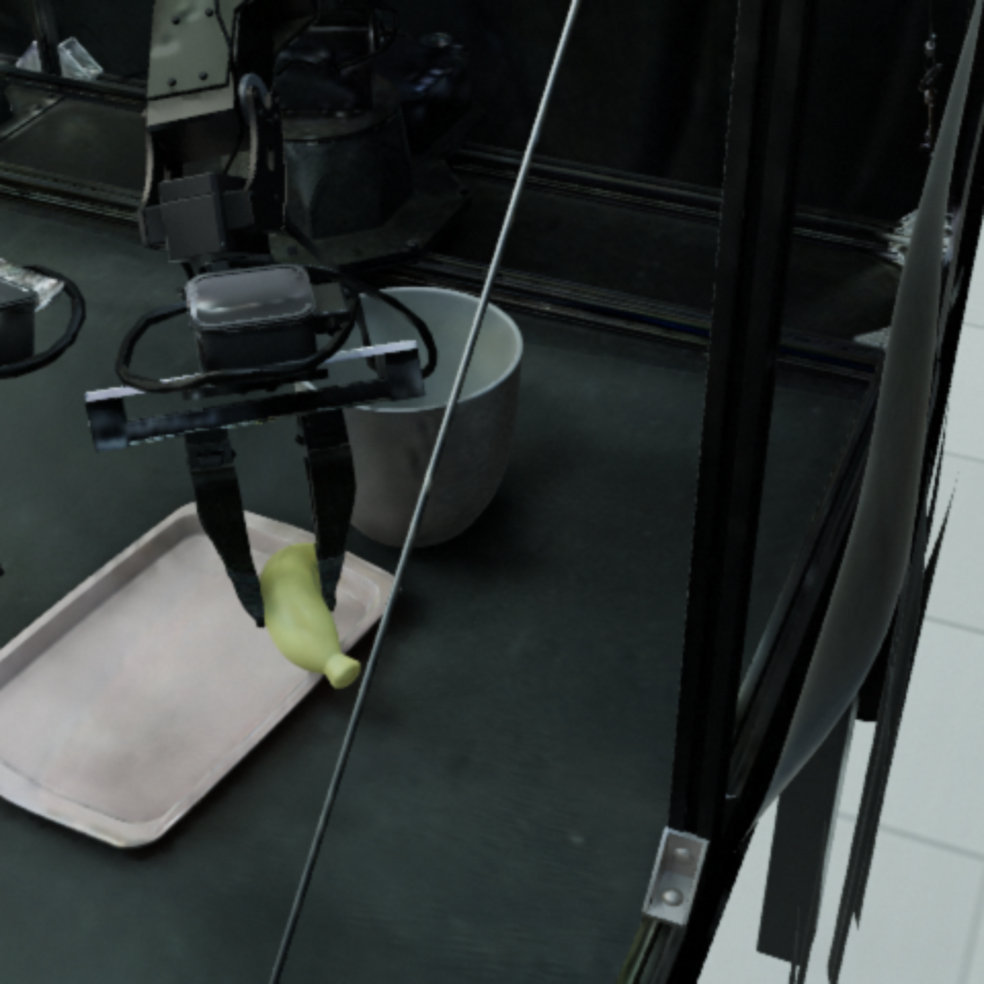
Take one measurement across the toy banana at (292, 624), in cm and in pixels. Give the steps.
True span ~ 3.0 cm
Edges: (269, 634), (329, 611)
Apparent span = sqrt((329 - 269)**2 + (634 - 611)**2) = 64 px
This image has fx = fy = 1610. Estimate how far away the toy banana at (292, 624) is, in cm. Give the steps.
Distance = focal length * true span / apparent span = 1610 * 3.0 / 64 = 75.5 cm
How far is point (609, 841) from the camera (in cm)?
74.0
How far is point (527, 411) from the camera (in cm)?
100.8
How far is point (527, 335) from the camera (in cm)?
107.8
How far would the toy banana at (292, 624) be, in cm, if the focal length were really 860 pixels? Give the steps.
Distance = focal length * true span / apparent span = 860 * 3.0 / 64 = 40.3 cm
